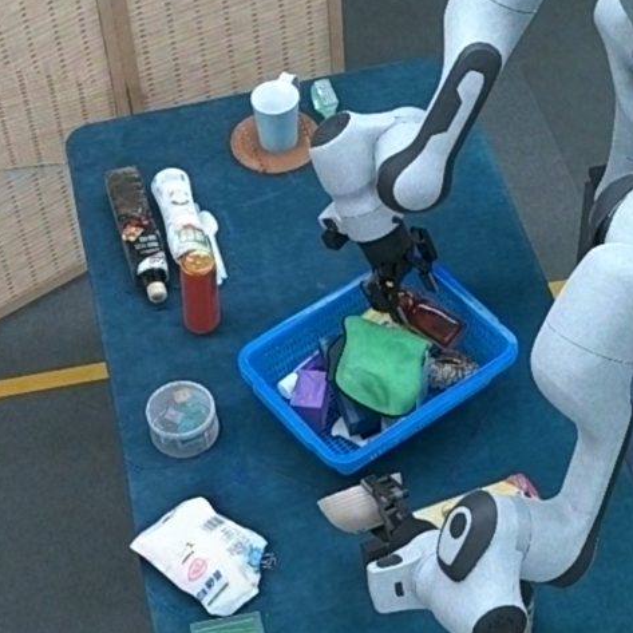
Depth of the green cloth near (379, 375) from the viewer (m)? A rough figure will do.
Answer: 2.4 metres
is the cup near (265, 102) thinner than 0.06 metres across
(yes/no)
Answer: no
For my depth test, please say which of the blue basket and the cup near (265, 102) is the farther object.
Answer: the cup
